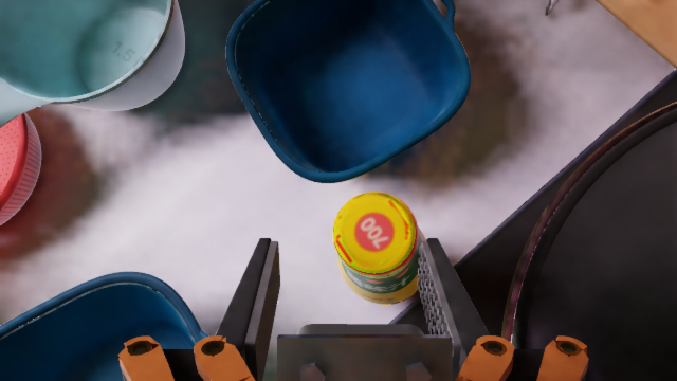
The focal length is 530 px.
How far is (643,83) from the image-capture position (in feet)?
1.569

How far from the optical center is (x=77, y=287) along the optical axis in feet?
1.338

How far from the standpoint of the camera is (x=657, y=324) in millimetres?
262

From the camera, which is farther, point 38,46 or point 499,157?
point 38,46

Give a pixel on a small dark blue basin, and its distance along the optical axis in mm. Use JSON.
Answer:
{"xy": [391, 59], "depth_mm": 507}

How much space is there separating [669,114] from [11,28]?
531 mm

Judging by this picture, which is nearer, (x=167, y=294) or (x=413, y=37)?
(x=167, y=294)

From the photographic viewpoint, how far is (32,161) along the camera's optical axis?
1.635 ft

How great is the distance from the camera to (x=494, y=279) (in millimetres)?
451

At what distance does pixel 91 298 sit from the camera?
0.416 m

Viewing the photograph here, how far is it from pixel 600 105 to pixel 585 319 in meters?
0.270

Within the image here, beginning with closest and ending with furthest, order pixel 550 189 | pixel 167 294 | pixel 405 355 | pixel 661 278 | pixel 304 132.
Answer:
1. pixel 405 355
2. pixel 661 278
3. pixel 167 294
4. pixel 550 189
5. pixel 304 132

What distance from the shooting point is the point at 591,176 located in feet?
0.977

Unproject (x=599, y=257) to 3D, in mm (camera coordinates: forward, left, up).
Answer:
(283, -139, -36)

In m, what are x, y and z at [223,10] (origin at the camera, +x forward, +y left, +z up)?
(0.544, 0.117, 0.185)

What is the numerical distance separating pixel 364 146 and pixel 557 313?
0.833 ft

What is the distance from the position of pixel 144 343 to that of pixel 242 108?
1.309ft

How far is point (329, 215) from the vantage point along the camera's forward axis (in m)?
0.486
